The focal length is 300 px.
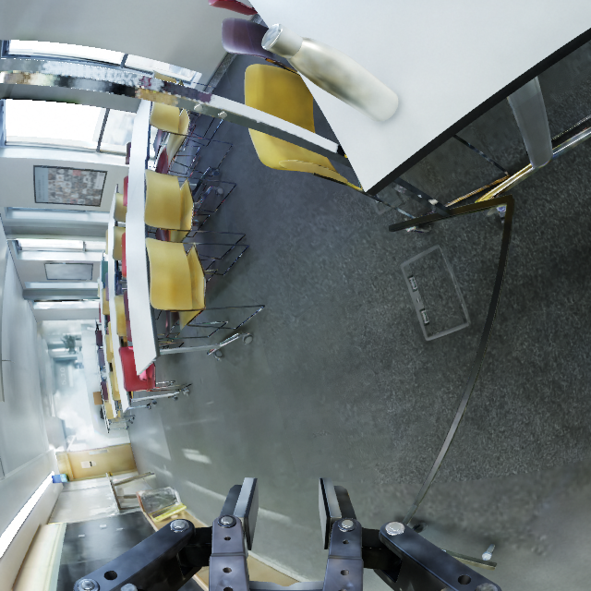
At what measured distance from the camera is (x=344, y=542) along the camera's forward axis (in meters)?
0.085

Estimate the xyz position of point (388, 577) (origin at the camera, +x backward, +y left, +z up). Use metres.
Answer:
(-0.077, -0.036, -0.110)

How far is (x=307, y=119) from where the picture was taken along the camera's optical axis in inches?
35.09

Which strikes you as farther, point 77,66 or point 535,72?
point 535,72

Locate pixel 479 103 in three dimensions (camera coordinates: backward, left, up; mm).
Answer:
(-318, -267, 278)

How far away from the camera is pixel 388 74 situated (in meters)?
0.430

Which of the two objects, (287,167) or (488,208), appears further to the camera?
(488,208)

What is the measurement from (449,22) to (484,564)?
163.4 centimetres

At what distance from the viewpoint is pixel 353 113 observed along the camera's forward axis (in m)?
0.499

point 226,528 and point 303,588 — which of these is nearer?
point 303,588

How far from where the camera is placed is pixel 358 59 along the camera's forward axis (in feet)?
1.560

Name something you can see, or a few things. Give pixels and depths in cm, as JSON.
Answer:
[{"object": "silver metal bottle", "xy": [364, 89], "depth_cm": 36.9}]

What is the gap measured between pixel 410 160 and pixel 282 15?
29.86 inches

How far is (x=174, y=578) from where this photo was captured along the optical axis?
70 millimetres

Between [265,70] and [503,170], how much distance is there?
2.845 ft

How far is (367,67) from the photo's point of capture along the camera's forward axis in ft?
1.513

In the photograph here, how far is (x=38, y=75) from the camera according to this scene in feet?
0.644

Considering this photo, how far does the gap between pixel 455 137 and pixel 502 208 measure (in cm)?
33.5
